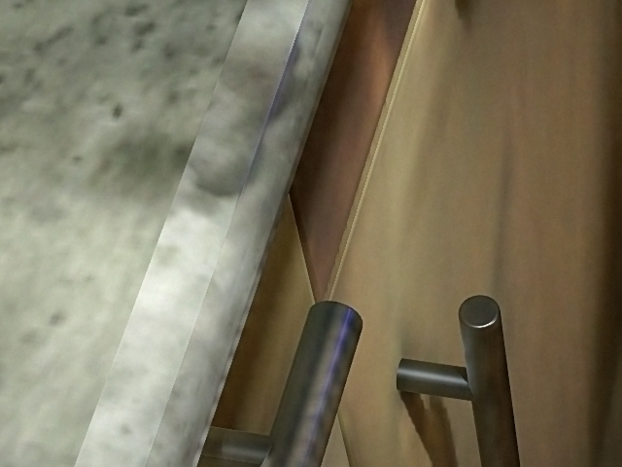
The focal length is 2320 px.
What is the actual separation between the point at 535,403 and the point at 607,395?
21.5cm

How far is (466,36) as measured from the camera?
70.9 cm

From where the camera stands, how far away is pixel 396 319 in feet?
2.19

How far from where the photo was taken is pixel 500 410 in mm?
673

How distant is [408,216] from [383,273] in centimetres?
2.8

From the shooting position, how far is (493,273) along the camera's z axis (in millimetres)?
801

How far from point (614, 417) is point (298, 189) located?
2.104 ft

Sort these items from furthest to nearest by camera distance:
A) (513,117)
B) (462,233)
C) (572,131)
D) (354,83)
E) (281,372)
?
(572,131) > (513,117) > (462,233) > (354,83) > (281,372)

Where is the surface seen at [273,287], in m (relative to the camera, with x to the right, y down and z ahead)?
(-0.009, 0.013, 0.538)

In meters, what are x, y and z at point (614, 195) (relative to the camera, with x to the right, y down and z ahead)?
(0.140, -0.018, 1.065)

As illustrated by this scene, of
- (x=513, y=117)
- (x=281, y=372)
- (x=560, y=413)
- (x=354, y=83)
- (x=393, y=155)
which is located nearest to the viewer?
(x=281, y=372)

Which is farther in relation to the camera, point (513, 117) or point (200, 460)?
point (513, 117)

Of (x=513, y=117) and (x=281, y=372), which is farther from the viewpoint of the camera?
(x=513, y=117)

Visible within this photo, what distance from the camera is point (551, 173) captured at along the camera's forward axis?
0.89m

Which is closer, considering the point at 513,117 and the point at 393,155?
the point at 393,155

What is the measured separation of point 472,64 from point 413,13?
8.1 centimetres

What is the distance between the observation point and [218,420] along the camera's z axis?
509 mm

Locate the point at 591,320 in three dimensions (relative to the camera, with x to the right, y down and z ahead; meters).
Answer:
(0.126, 0.039, 1.043)

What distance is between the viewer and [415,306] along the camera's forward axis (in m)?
0.69

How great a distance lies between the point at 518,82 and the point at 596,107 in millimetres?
183

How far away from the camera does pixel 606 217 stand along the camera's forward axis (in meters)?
1.05

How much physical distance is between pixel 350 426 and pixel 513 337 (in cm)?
23.6

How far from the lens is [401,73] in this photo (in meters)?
0.64
